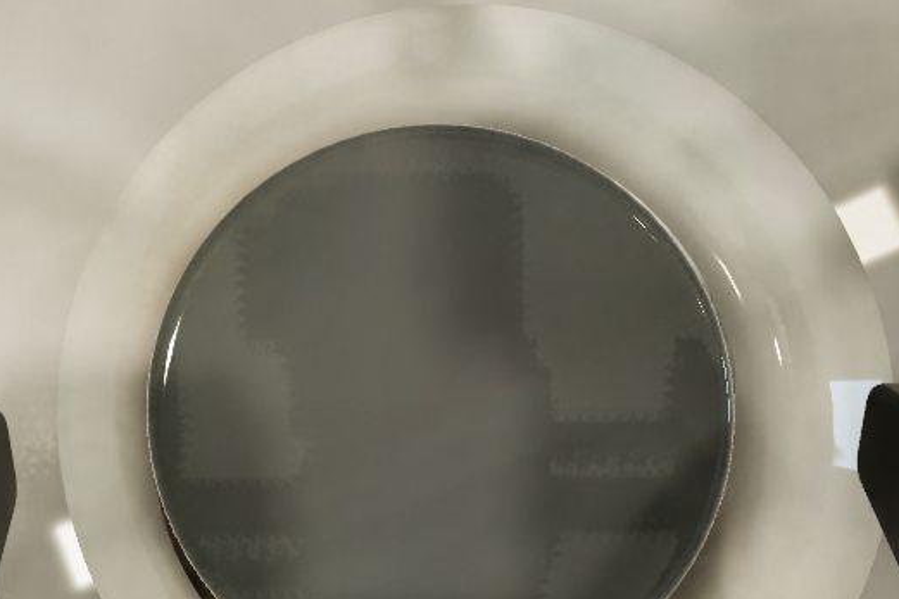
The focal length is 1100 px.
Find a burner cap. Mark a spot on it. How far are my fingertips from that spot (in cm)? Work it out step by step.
Where the fingertips would meet: at (436, 446), depth ≈ 11.1 cm
Burner cap: at (344, 420), depth ≈ 12.5 cm
Forward = object depth - fingertip depth = 12.5 - 11.1 = 1.4 cm
Right of the fingertips ≈ -0.9 cm
Down from the fingertips ≈ -0.1 cm
Straight-line distance = sqrt(forward^2 + right^2 + down^2) = sqrt(1.4^2 + (-0.9)^2 + (-0.1)^2) = 1.7 cm
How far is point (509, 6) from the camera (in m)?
0.148
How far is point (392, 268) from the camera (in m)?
0.124
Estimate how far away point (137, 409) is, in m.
0.136
